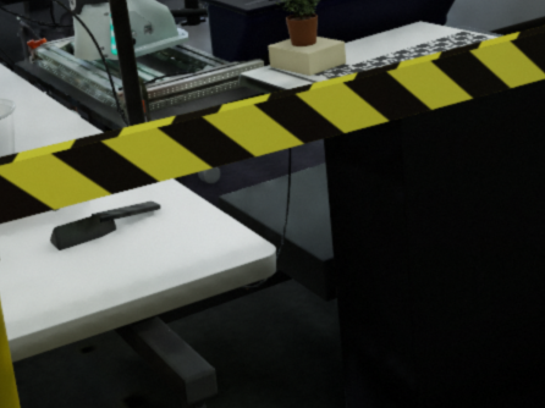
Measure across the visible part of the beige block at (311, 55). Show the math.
Physical size ≈ 12.9 cm
Edge pixels: (270, 59), (345, 53)
Size in the image = sqrt((345 - 270)^2 + (59 - 53)^2) = 75 px
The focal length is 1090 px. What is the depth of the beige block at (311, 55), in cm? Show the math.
Distance from the camera = focal length * physical size / size in the image = 1090 * 12.9 / 75 = 187.5 cm
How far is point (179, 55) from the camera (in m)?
2.087
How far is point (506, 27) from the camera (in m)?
2.107
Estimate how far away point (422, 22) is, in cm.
205.4
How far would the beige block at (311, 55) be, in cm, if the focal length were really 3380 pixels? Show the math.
Distance from the camera = focal length * physical size / size in the image = 3380 * 12.9 / 75 = 581.4 cm
